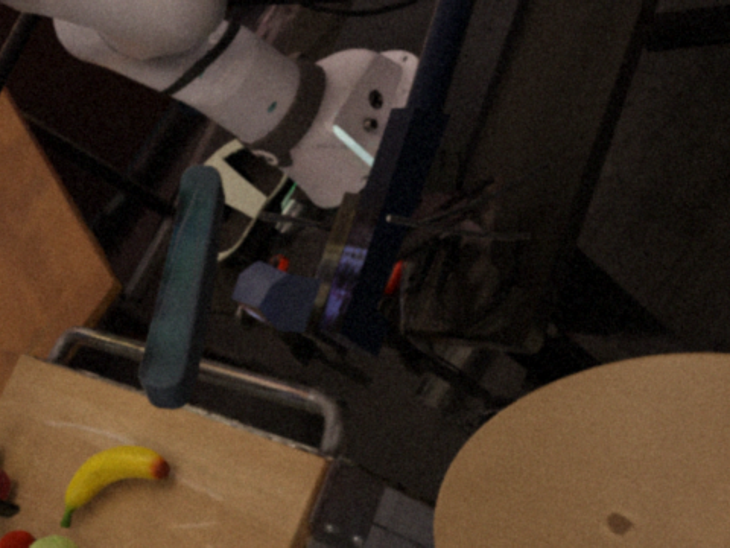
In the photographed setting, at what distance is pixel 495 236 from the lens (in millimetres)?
752

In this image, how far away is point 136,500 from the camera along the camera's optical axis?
124.0cm

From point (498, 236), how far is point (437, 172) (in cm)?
60.6

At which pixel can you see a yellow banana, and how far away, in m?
(131, 457), 1.219 m

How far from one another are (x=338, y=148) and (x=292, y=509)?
0.468 metres

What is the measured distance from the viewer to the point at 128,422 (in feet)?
4.339

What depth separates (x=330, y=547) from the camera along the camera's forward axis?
3.499 feet

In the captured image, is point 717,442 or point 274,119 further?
point 274,119

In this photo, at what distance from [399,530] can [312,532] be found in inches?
4.27

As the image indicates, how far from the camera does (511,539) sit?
0.996 m

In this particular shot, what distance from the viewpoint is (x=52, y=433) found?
4.713 feet

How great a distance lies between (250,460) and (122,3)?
471 millimetres

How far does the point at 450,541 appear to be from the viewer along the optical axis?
102.5 cm

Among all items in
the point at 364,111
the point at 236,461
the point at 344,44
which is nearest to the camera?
the point at 236,461

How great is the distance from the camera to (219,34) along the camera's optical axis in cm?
128.9

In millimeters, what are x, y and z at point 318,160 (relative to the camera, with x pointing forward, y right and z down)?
(1353, -55, -135)

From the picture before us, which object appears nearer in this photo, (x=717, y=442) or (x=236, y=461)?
(x=717, y=442)

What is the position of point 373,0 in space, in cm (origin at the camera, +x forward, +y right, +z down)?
(161.4, 1.2, -38.7)
